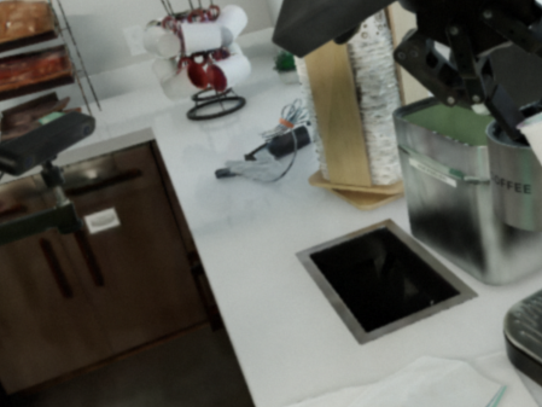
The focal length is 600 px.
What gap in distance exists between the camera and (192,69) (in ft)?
6.134

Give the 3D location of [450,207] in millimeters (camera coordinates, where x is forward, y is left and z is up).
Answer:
(852, -260, -5)

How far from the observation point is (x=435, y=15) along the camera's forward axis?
377mm

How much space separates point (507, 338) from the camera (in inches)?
27.14

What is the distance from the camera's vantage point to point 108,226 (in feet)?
6.990

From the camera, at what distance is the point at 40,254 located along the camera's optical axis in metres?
2.107

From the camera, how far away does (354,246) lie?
1066mm

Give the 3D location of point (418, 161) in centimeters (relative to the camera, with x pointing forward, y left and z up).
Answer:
(89.4, -22.3, 6.4)

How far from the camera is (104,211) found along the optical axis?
210.9cm

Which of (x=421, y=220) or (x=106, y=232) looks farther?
(x=106, y=232)

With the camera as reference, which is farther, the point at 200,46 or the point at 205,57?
the point at 205,57

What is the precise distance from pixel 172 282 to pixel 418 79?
1.947m

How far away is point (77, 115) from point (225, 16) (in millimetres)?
1160

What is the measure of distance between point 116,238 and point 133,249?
0.234 ft

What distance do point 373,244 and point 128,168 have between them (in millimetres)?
1218

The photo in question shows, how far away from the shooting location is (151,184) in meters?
2.131

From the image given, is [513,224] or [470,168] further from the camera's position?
[470,168]

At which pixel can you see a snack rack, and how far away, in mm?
[46,29], 2065 mm
